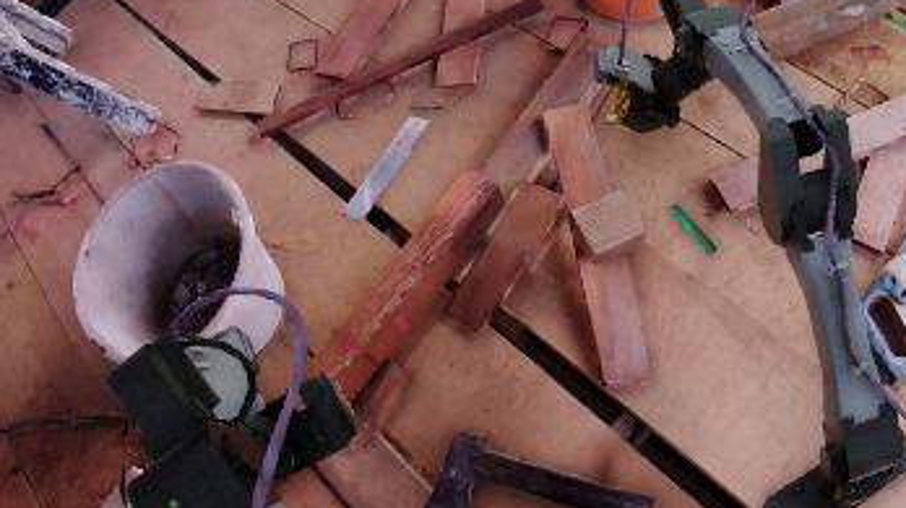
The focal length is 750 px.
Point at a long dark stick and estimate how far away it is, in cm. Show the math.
Location: (464, 32)
Edge pixels: (257, 130), (541, 0)
Size in the image = sqrt((541 - 257)**2 + (130 - 0)**2) = 312 px
Real size ~ 52.5 cm
Distance = focal length * real size / size in the image = 750 * 52.5 / 312 = 126.2 cm
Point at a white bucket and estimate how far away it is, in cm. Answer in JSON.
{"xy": [204, 212], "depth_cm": 108.3}
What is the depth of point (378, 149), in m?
1.181
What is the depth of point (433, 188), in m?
1.112
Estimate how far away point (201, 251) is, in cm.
114.6
